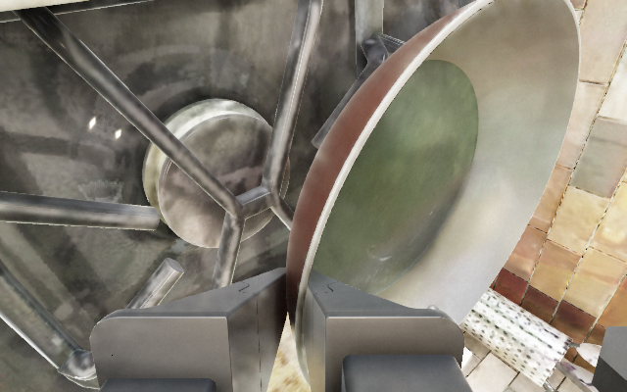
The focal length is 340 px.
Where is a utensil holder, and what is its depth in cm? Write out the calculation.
Position in the image: (491, 319)
Endpoints: (500, 356), (531, 313)
Size in pixels = √((531 − 500)² + (356 − 313)²) = 53 px
Real size ≈ 8.1 cm
Distance = focal length × real size ÷ size in pixels = 340 × 8.1 ÷ 53 = 52.0 cm
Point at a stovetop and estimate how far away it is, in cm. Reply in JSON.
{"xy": [280, 148], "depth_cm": 18.1}
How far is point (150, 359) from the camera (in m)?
0.072
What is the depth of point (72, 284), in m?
0.210
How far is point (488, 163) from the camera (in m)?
0.229
